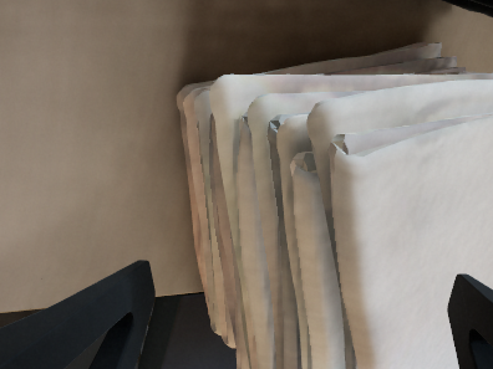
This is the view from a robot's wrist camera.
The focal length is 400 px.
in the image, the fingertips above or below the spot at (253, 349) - Above.
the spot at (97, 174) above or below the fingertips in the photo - Above.
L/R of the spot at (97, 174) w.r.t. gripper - Left.
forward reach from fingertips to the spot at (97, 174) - 74 mm.
